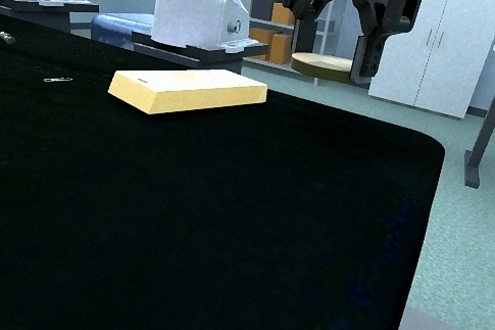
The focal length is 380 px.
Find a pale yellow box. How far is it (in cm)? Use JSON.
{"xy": [170, 94], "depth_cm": 34.3}
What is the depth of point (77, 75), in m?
0.434
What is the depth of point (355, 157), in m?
0.333
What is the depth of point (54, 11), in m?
0.890
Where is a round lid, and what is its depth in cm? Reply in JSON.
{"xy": [314, 61], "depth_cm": 33.2}
